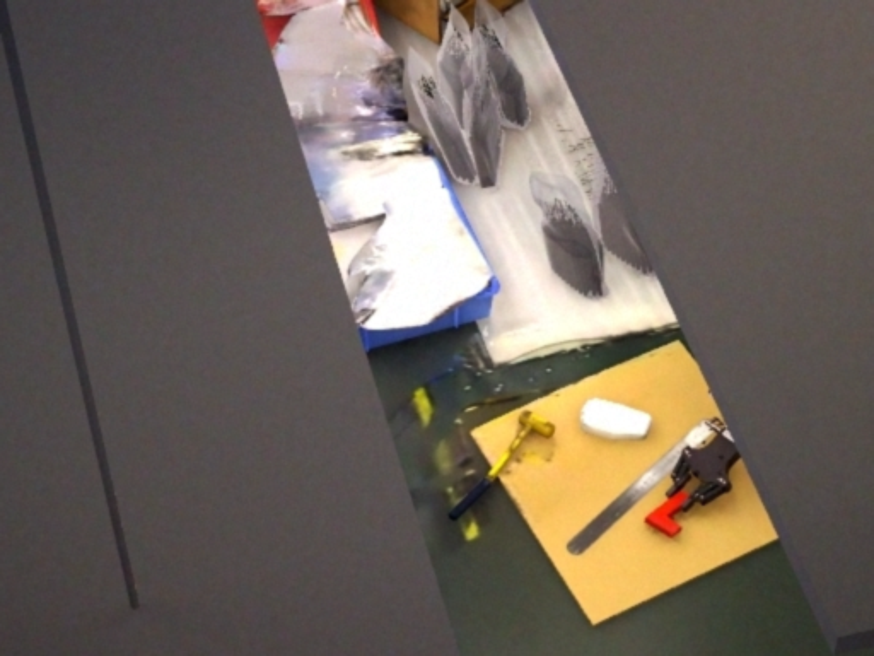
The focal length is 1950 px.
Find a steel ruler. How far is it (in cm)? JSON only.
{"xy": [593, 528], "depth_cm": 288.5}
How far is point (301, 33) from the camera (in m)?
3.548
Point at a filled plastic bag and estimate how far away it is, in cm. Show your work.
Location: (434, 108)
Edge pixels: (408, 51), (472, 184)
Size in pixels = √((472 − 408)² + (184 − 51)²) = 148 px
Actual size ≈ 25.6 cm
Depth = focal length × actual size / size in pixels = 1950 × 25.6 / 148 = 337.3 cm
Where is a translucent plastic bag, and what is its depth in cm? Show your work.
Location: (485, 106)
Edge pixels: (467, 56), (498, 189)
Size in pixels = √((498 − 467)² + (189 − 56)²) = 137 px
Actual size ≈ 24.0 cm
Depth = focal length × actual size / size in pixels = 1950 × 24.0 / 137 = 341.6 cm
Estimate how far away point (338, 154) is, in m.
3.332
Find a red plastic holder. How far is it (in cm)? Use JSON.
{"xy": [658, 516], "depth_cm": 287.1}
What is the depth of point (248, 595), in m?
1.536
